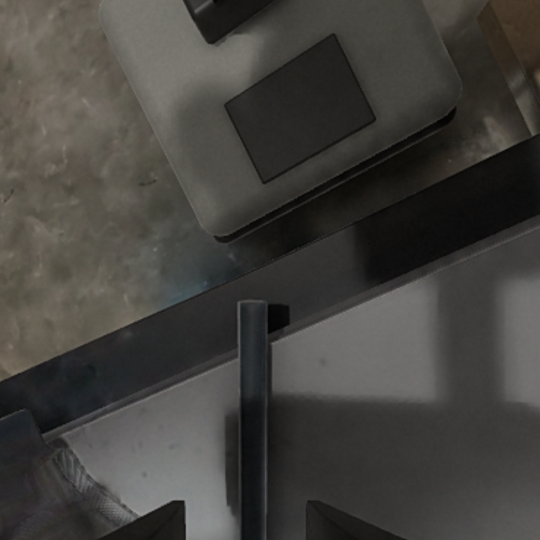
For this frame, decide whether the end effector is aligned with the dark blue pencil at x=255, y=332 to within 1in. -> no
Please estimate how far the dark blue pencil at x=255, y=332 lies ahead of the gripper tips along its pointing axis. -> 0.6in
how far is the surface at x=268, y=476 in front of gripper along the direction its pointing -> 1.0in
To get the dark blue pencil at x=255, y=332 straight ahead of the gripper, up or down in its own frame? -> up
